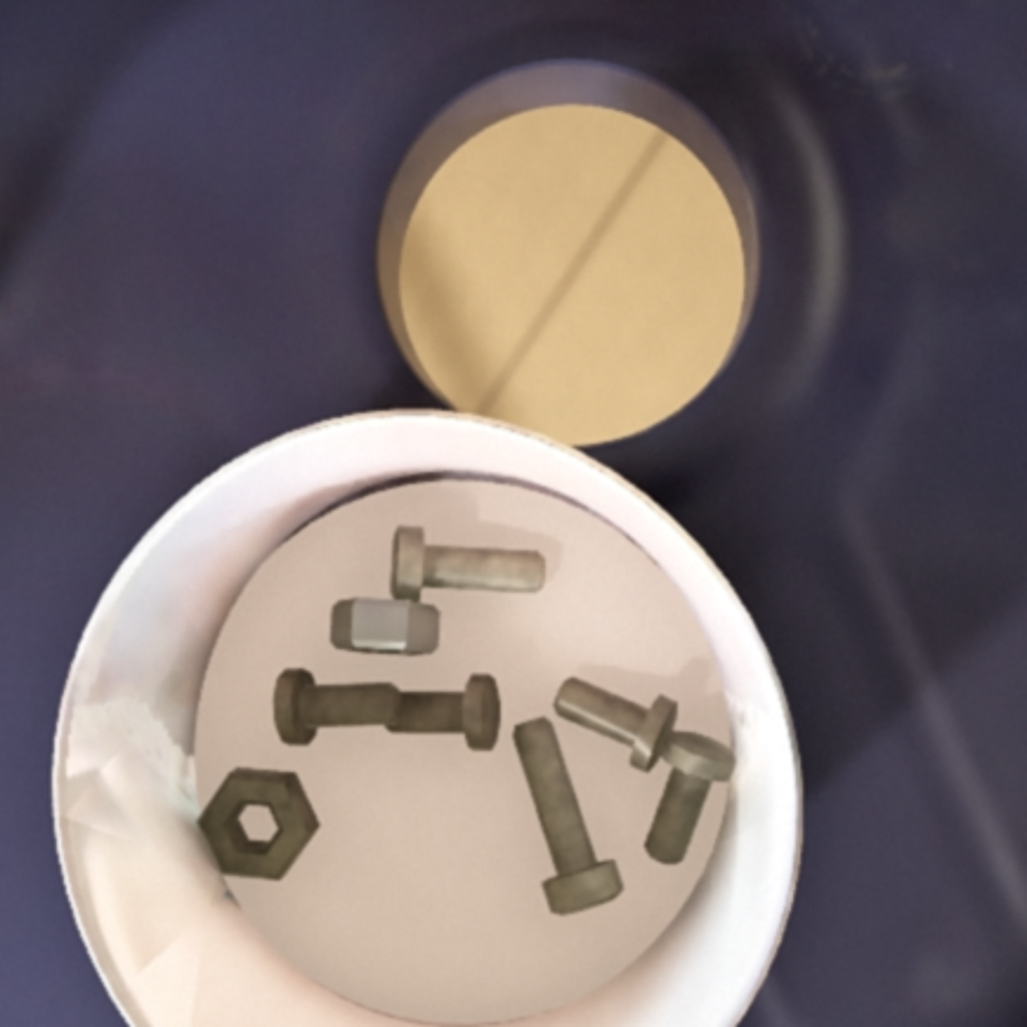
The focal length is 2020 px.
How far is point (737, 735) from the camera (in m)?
0.202
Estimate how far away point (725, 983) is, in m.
0.178
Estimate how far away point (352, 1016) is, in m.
0.210
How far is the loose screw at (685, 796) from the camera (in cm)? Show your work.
True span: about 1.4 cm
Edge pixels: (663, 863), (705, 736)
Span in the image = sqrt((705 - 663)^2 + (863 - 736)^2) = 134 px
Distance = focal length * true span / span in the image = 2020 * 1.4 / 134 = 21.1 cm
